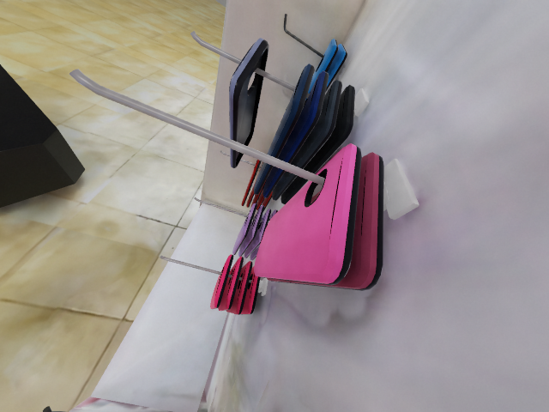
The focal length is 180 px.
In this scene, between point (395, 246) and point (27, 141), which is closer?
point (395, 246)

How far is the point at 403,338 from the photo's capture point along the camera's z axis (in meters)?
0.069

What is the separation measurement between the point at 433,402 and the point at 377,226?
0.189 ft

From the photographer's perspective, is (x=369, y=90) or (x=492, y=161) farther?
(x=369, y=90)

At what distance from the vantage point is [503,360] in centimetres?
4.6

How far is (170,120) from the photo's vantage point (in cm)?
8.4

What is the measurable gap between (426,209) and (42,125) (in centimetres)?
108.8

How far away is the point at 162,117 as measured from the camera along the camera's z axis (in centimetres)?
8.4

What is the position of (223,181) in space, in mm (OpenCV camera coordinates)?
(-180, -86, 618)

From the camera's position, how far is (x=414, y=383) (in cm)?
6.2

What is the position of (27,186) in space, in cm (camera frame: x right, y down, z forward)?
(-90.0, -7.0, 63.7)

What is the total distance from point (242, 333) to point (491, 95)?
0.401m

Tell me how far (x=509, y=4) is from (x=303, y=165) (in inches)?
5.30

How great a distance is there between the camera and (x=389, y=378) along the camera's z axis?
6.9 centimetres

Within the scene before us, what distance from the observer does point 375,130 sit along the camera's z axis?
0.434 ft

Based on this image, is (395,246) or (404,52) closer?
(395,246)

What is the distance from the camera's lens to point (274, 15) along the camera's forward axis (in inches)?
11.44
